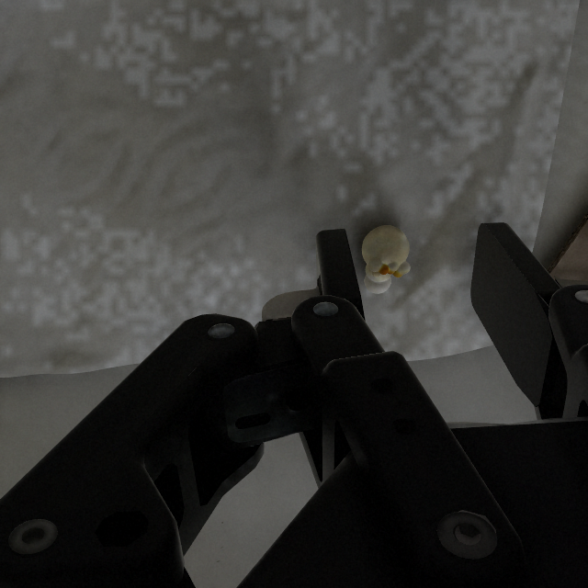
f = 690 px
closer to camera (the spot at (x=360, y=445) vs the spot at (x=120, y=378)): spot at (x=360, y=445)
range to the spot at (x=204, y=412) (centimeters): 12
camera depth of the spot at (x=103, y=525) (centimeters): 8
estimated depth of the spot at (x=403, y=453) (centimeters): 8
the spot at (x=494, y=145) camera depth (centimeters): 17
the spot at (x=436, y=255) depth (centimeters): 18
